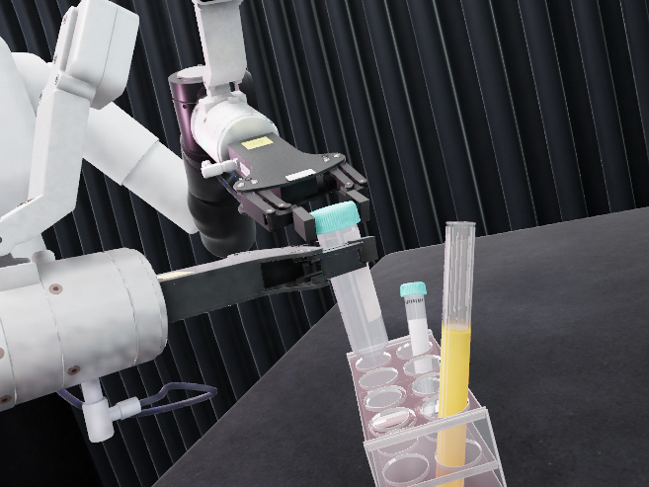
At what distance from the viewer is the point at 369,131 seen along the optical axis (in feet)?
3.939

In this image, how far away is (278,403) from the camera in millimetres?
585

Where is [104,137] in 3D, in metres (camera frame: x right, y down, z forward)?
(-0.307, -0.147, 0.761)

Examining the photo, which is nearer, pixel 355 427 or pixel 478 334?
pixel 355 427

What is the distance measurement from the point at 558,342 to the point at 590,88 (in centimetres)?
67.4

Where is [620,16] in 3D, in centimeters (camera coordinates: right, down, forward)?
(56.6, -43.4, 101.8)

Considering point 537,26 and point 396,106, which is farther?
point 396,106

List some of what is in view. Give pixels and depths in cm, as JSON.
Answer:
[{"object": "large centrifuge tube", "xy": [367, 309], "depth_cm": 35.9}, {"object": "test tube", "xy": [451, 404], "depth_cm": 33.4}, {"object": "small centrifuge tube", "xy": [415, 304], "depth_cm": 44.8}]

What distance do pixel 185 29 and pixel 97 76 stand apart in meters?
1.233

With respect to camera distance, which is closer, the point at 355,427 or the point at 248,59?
the point at 355,427

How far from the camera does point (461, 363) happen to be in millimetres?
332

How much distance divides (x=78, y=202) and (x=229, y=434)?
4.162 ft

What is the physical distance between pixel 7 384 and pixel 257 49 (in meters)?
1.194

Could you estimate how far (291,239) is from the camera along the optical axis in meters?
1.318

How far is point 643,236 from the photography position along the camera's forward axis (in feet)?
2.553

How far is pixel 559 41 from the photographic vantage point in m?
1.072

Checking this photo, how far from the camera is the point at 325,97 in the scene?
1230 millimetres

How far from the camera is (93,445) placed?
1.818 m
